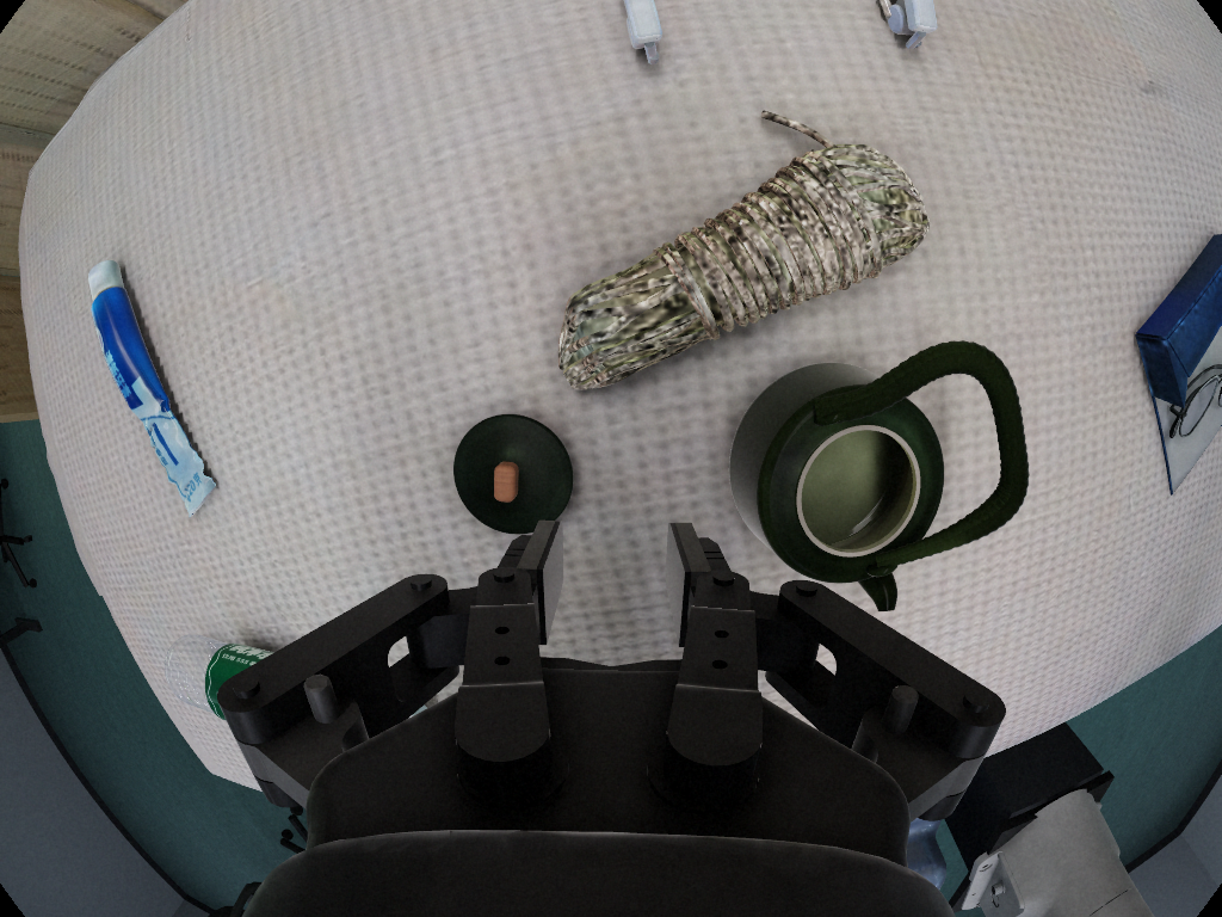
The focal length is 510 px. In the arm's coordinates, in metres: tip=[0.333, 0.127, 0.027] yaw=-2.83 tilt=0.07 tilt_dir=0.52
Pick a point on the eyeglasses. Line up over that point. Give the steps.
Eyeglasses: pixel (1187, 422)
Where the gripper would land: (631, 466)
Error right in the picture ≈ 0.409 m
Error up in the picture ≈ 0.047 m
Picture right, in the arm's axes = (cos(yaw), sin(yaw)) = (cos(-2.83), sin(-2.83)) = (-0.952, -0.307)
Picture up, in the arm's axes = (-sin(yaw), cos(yaw)) = (0.307, -0.952)
Move = error right × picture right + error up × picture up = 0.409 × (-0.952, -0.307) + 0.047 × (0.307, -0.952) = (-0.375, -0.170) m
New position = tip + move = (0.333, 0.127) + (-0.375, -0.170) = (-0.042, -0.043) m
Distance to move = √((-0.375)² + (-0.170)²) = 0.412 m
Already lined up (within 0.02 m)? 0.412 ≥ 0.02, so no
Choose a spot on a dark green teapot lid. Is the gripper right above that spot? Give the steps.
Dark green teapot lid: pixel (530, 473)
Where the gripper would land: (631, 466)
Error right in the picture ≈ -0.046 m
Error up in the picture ≈ 0.000 m
Picture right, in the arm's axes = (cos(yaw), sin(yaw)) = (cos(-2.83), sin(-2.83)) = (-0.952, -0.307)
Picture up, in the arm's axes = (-sin(yaw), cos(yaw)) = (0.307, -0.952)
Move = error right × picture right + error up × picture up = -0.046 × (-0.952, -0.307) + 0.000 × (0.307, -0.952) = (0.044, 0.014) m
New position = tip + move = (0.333, 0.127) + (0.044, 0.014) = (0.377, 0.141) m
Distance to move = √(0.044² + 0.014²) = 0.046 m
Lined up (within 0.02 m)? 0.046 ≥ 0.02, so no
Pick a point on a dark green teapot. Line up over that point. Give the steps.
Dark green teapot: pixel (864, 516)
Where the gripper would land: (631, 466)
Error right in the picture ≈ 0.123 m
Error up in the picture ≈ -0.022 m
Picture right, in the arm's axes = (cos(yaw), sin(yaw)) = (cos(-2.83), sin(-2.83)) = (-0.952, -0.307)
Picture up, in the arm's axes = (-sin(yaw), cos(yaw)) = (0.307, -0.952)
Move = error right × picture right + error up × picture up = 0.123 × (-0.952, -0.307) + (-0.022) × (0.307, -0.952) = (-0.124, -0.017) m
New position = tip + move = (0.333, 0.127) + (-0.124, -0.017) = (0.209, 0.110) m
Distance to move = √((-0.124)² + (-0.017)²) = 0.125 m
Already lined up (within 0.02 m)? 0.125 ≥ 0.02, so no
